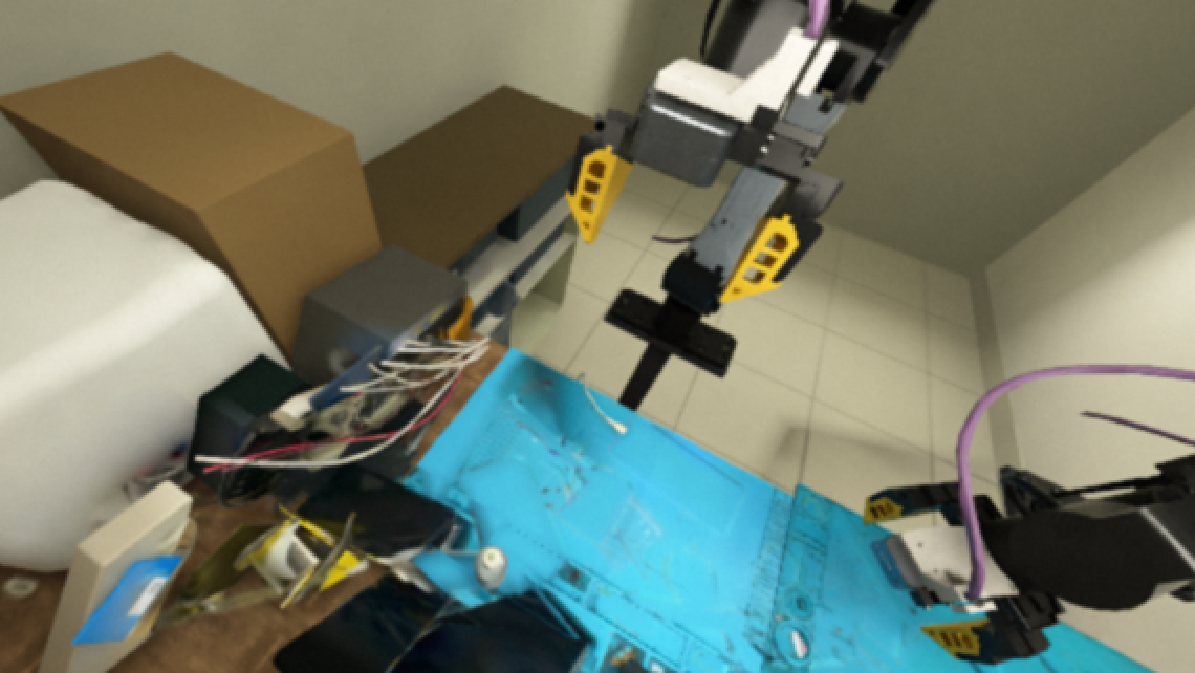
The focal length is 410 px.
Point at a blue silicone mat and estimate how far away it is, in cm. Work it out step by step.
Pixel: (692, 596)
Endpoints: (612, 568), (768, 633)
Size in the image = √((768 - 612)² + (633 - 568)²) = 169 px
Actual size ≈ 17.6 cm
Depth = focal length · actual size / size in the image = 410 · 17.6 / 169 = 42.7 cm
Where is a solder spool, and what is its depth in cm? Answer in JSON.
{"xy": [292, 565], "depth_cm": 35.1}
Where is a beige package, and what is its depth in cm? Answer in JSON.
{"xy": [133, 558], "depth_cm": 30.3}
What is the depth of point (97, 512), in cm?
36.5
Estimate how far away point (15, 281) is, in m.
0.326
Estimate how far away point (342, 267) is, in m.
0.537
